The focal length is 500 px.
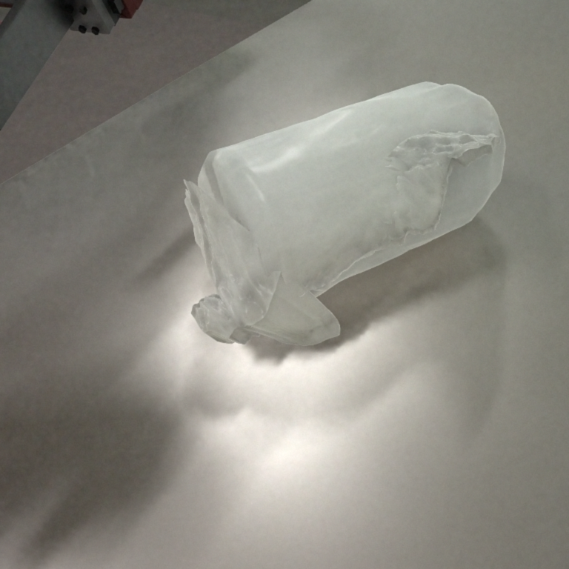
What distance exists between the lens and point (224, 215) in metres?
0.30

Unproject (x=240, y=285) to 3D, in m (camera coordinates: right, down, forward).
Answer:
(-0.027, 0.001, 0.306)

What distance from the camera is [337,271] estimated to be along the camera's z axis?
1.026ft

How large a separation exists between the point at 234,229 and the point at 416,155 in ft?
0.40

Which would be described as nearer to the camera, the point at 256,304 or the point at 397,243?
the point at 256,304

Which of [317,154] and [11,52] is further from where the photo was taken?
[317,154]

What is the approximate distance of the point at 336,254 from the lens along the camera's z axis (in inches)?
12.15

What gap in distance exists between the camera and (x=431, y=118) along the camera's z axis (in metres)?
0.33

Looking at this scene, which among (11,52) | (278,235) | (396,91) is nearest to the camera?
(11,52)

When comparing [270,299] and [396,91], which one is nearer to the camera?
[270,299]

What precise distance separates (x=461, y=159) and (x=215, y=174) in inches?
5.79

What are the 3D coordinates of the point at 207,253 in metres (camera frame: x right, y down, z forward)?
(-0.051, -0.021, 0.333)

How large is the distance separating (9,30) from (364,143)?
0.638 ft

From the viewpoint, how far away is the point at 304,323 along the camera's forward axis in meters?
0.32

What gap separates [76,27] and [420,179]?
212mm

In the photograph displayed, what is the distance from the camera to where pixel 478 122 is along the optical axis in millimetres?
333

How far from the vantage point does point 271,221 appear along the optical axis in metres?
0.28

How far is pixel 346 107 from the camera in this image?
346 millimetres

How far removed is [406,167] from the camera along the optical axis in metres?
0.31

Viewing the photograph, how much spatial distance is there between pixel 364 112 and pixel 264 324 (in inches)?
6.05

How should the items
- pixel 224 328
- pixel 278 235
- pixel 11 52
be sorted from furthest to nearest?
pixel 224 328 → pixel 278 235 → pixel 11 52

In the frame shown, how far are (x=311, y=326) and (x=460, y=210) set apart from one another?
0.458 ft

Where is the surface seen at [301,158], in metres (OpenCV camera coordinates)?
(0.010, -0.074, 0.294)
